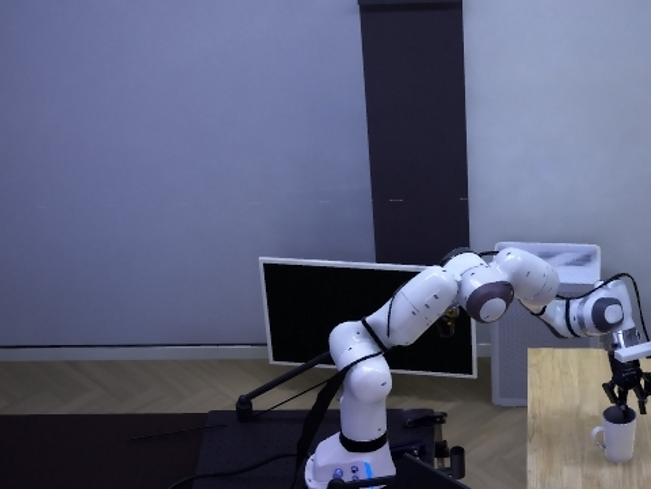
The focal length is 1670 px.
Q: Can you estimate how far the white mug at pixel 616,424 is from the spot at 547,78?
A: about 1.53 m
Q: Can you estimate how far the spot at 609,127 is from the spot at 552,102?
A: about 0.21 m
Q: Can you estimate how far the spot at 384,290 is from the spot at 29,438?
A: about 1.49 m
